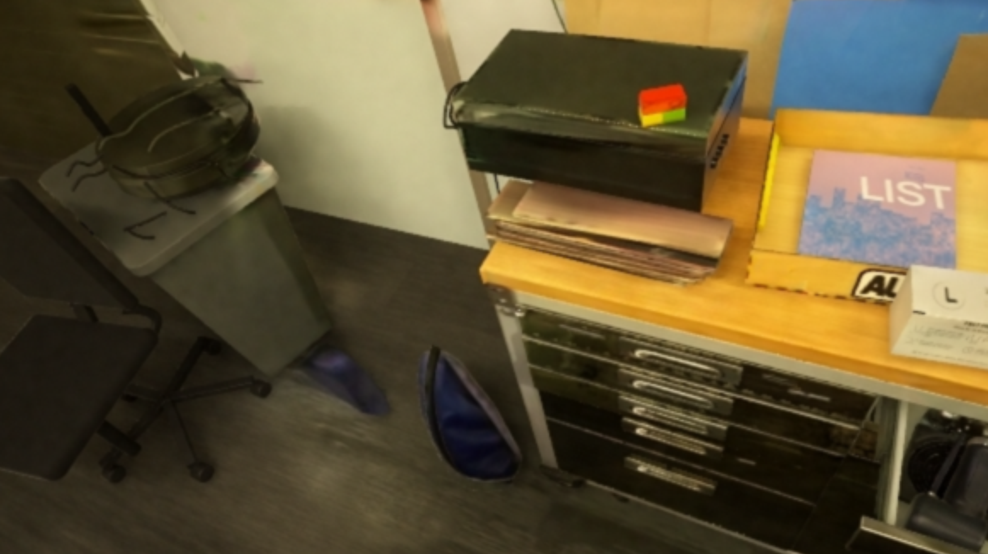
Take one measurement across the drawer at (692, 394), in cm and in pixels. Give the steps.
Physical span ≈ 57.4 cm
Endpoints: (525, 349), (855, 439)
Span in the image = √((855 − 525)² + (439 − 349)²) = 342 px
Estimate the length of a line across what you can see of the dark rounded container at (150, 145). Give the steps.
Physical span ≈ 43.7 cm
Endpoints: (95, 145), (254, 145)
Span in the image = 254 − 95 = 159 px
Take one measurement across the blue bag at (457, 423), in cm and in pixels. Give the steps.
Physical span ≈ 21.0 cm
Endpoints: (430, 439), (494, 404)
Span in the image = √((494 − 430)² + (439 − 404)²) = 73 px
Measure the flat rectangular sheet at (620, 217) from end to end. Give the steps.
Physical span ≈ 34.0 cm
Endpoints: (523, 196), (725, 241)
Span in the image = √((725 − 523)² + (241 − 196)²) = 207 px
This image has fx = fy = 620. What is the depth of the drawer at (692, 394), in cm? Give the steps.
Depth = focal length × physical span / span in the image = 620 × 57.4 / 342 = 104.1 cm
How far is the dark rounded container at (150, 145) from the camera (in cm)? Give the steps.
Depth = focal length × physical span / span in the image = 620 × 43.7 / 159 = 170.4 cm
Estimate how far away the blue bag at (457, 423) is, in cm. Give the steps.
Depth = focal length × physical span / span in the image = 620 × 21.0 / 73 = 178.4 cm
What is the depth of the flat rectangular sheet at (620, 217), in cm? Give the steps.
Depth = focal length × physical span / span in the image = 620 × 34.0 / 207 = 101.8 cm
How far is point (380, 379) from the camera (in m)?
2.157
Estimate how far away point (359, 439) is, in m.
2.022
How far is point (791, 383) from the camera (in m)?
0.942
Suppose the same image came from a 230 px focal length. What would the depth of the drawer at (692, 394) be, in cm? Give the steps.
Depth = focal length × physical span / span in the image = 230 × 57.4 / 342 = 38.6 cm
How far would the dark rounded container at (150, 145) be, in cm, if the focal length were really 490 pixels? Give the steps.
Depth = focal length × physical span / span in the image = 490 × 43.7 / 159 = 134.7 cm
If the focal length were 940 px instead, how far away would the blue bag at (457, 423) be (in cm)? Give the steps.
Depth = focal length × physical span / span in the image = 940 × 21.0 / 73 = 270.4 cm
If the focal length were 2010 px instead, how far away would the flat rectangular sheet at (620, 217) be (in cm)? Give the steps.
Depth = focal length × physical span / span in the image = 2010 × 34.0 / 207 = 330.1 cm
